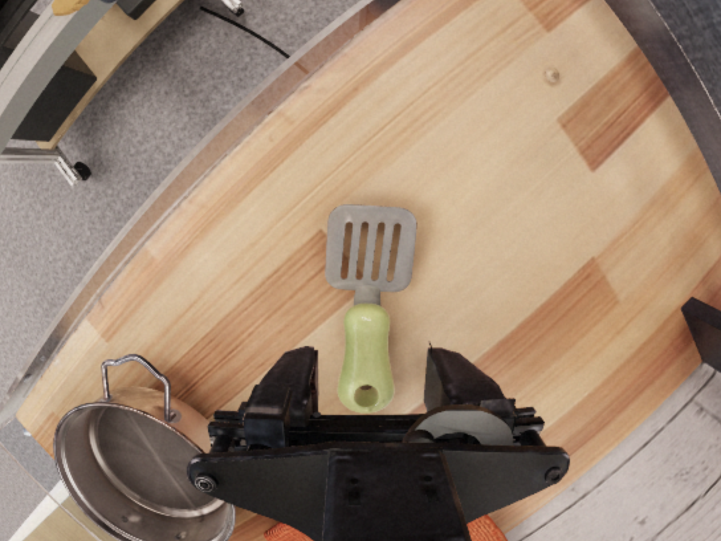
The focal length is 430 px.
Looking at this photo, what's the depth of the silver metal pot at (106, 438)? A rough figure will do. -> approx. 19 cm
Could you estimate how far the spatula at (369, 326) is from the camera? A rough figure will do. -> approx. 16 cm
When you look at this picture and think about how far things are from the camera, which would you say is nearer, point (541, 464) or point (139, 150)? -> point (541, 464)
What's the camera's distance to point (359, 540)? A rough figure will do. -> approx. 7 cm
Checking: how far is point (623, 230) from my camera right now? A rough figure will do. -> approx. 17 cm
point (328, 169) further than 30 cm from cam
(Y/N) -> N
